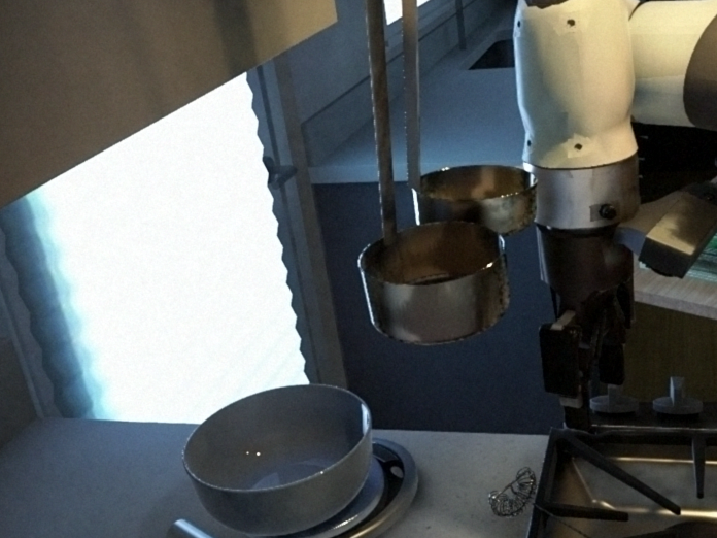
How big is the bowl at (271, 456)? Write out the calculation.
True size ≈ 17.5 cm
Edges: (196, 494), (371, 424)
Size in pixels = √((371 − 196)² + (494 − 424)²) = 188 px
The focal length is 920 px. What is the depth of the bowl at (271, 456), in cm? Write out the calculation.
Depth = focal length × true size / size in pixels = 920 × 17.5 / 188 = 85.6 cm
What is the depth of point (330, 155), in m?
2.108
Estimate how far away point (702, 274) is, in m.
1.334
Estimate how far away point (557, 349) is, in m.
0.696
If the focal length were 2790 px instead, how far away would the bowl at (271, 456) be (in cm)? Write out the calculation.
Depth = focal length × true size / size in pixels = 2790 × 17.5 / 188 = 259.7 cm
